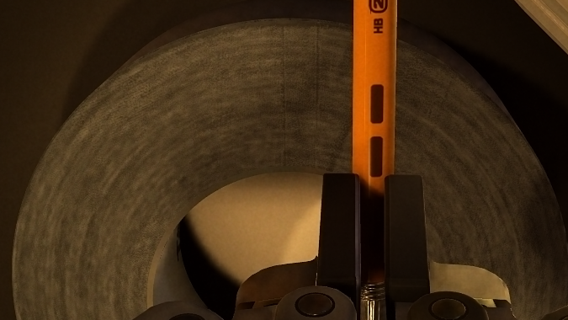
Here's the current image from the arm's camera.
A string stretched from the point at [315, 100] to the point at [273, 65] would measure 0.014m.
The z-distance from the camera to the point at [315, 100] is 0.261m.
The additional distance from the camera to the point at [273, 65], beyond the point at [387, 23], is 0.087m.
